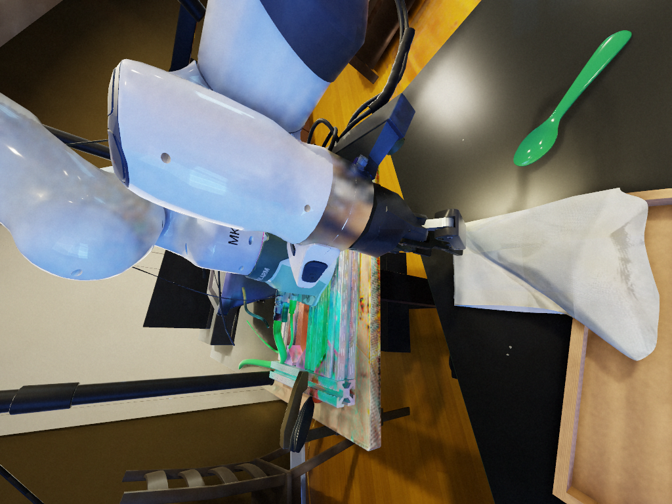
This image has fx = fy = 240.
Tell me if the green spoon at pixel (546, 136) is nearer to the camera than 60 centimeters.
yep
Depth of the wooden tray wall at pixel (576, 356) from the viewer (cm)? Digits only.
21.1
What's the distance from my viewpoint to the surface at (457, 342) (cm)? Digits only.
32.0
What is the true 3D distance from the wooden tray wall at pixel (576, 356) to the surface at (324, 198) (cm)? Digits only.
26.3
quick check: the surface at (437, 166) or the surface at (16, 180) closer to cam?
surface at (16, 180)
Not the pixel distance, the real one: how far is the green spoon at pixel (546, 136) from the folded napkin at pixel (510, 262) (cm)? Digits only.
16.1
